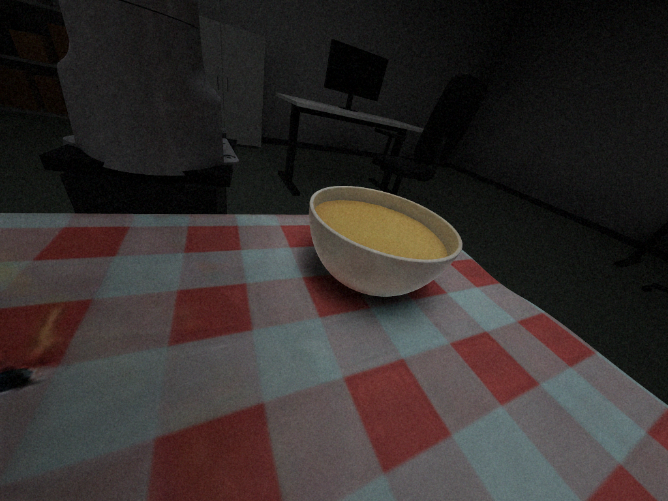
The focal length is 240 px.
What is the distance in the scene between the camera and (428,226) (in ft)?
0.69

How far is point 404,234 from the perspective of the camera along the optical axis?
0.615ft

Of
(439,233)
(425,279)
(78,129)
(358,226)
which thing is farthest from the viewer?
(78,129)

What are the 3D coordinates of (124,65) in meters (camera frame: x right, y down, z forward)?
(-0.189, -0.168, 0.216)

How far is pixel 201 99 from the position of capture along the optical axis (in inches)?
10.48

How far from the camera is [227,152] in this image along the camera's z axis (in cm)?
35.7

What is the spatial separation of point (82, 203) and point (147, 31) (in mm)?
183

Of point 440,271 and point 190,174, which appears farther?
point 190,174

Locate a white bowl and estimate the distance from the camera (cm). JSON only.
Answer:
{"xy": [379, 271], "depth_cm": 13.9}

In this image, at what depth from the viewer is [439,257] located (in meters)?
0.17

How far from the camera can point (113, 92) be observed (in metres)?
0.22

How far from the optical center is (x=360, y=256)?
137mm

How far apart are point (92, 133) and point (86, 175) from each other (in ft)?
0.14

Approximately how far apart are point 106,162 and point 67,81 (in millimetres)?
79

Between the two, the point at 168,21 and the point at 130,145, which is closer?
the point at 168,21

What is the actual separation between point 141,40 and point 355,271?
0.28 m

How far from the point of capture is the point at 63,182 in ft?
0.79

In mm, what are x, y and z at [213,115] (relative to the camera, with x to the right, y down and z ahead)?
(-143, -161, 283)
